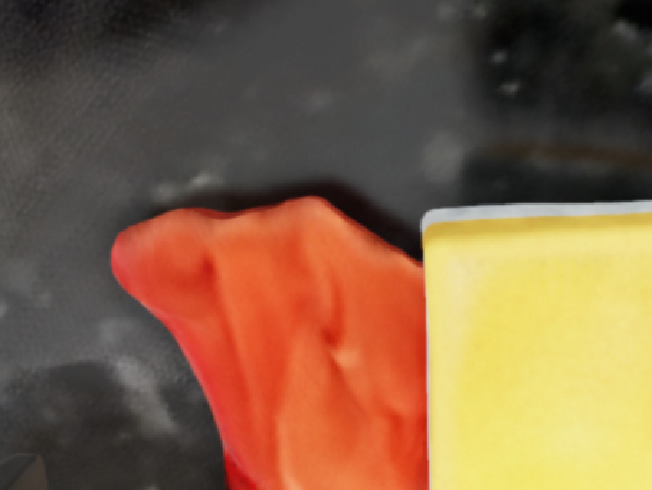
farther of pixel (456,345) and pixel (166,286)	Pixel (166,286)
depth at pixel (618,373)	23.7 cm
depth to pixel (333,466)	26.4 cm
